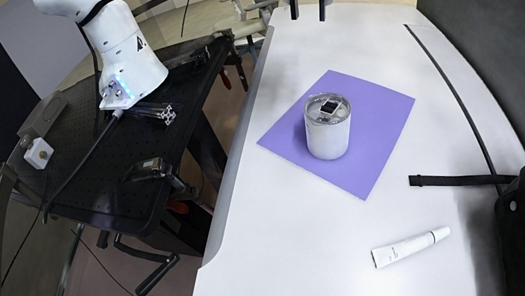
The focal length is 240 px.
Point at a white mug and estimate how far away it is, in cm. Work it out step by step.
Pixel: (320, 139)
Edges: (306, 136), (348, 137)
Size in pixels = √((348 − 306)² + (137 − 136)²) = 42 px
Real size ≈ 7.9 cm
Distance from the camera = focal length × real size / size in pixels = 240 × 7.9 / 42 = 45.1 cm
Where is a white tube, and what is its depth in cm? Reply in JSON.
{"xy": [392, 253], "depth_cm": 31.8}
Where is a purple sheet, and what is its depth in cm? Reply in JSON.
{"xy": [379, 113], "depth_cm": 50.2}
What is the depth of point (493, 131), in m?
0.405
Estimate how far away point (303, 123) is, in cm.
52.6
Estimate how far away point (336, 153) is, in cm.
43.8
